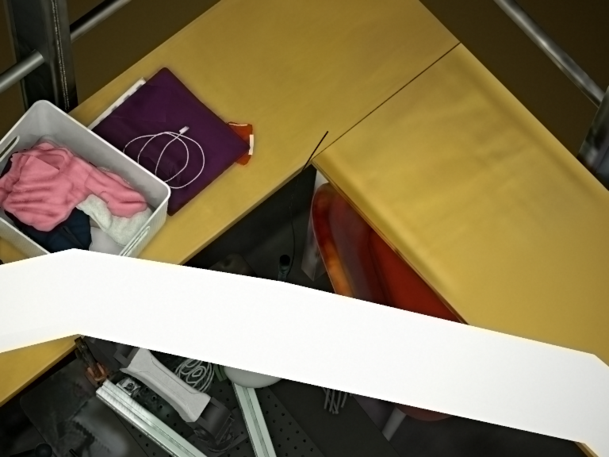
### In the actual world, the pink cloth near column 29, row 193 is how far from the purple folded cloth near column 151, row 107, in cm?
42

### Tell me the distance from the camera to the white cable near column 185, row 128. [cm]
453

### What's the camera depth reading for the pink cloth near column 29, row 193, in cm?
429

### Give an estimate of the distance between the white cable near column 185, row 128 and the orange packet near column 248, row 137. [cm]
15

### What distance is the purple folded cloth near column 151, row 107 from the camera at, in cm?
455

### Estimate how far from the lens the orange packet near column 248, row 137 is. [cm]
454

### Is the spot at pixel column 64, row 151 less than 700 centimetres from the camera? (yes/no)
Yes

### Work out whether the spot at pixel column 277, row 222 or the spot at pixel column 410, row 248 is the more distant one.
spot at pixel column 277, row 222

